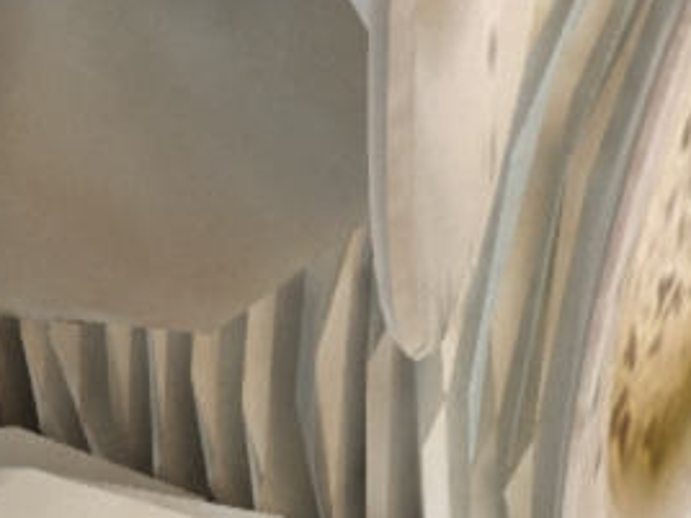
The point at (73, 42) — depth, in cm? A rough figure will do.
~22 centimetres.
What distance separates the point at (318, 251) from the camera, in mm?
~279 millimetres.
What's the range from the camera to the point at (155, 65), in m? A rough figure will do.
~0.24 metres.
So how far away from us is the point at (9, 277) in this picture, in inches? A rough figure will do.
~8 inches.
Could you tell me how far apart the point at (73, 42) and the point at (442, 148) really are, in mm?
~53 millimetres.
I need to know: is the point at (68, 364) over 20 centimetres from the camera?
Yes.
